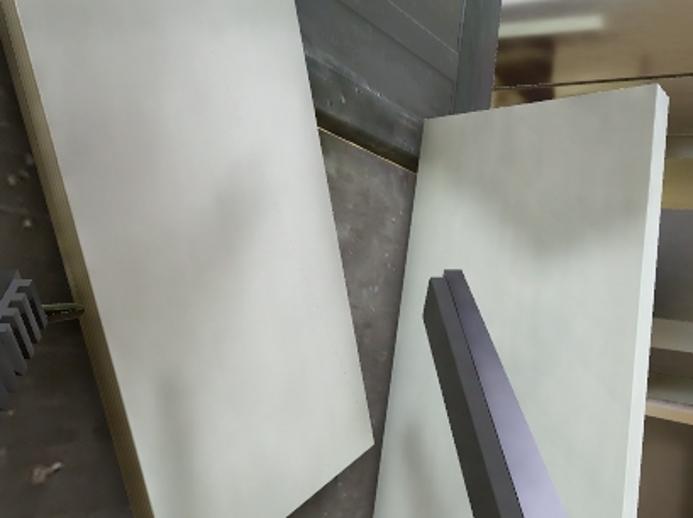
### How far from the spot at column 619, row 225 is the white board at column 202, row 205? No need to be exact.
Approx. 19cm.

### Camera-to-white board at column 202, row 205 range? No need to be exact.
Approx. 22cm.

### So which is further, the spot at column 34, row 407 or the spot at column 648, row 412?
The spot at column 648, row 412.

### Give me the depth of the spot at column 56, row 231. No need to be exact.
Approx. 19cm.

### The spot at column 648, row 412 to the spot at column 34, row 407, how far? No need to be exact.
Approx. 109cm.

### What distance separates the spot at column 151, row 7 from the camera? No need to be exact.
Approx. 20cm.

### Check if the spot at column 94, row 185 is closer to camera than the spot at column 619, row 225. True or false?
True.

### Range to the spot at column 571, row 410? No need to be exact.
Approx. 28cm.

